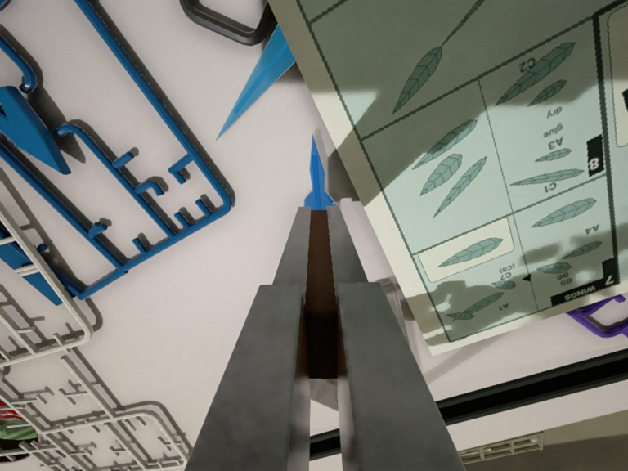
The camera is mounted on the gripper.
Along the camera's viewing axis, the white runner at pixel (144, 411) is 15.1 cm out.
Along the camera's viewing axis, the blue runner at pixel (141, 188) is 9.8 cm out.
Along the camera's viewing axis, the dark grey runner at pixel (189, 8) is 7.6 cm out.
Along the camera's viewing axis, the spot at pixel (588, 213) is 9.7 cm out.
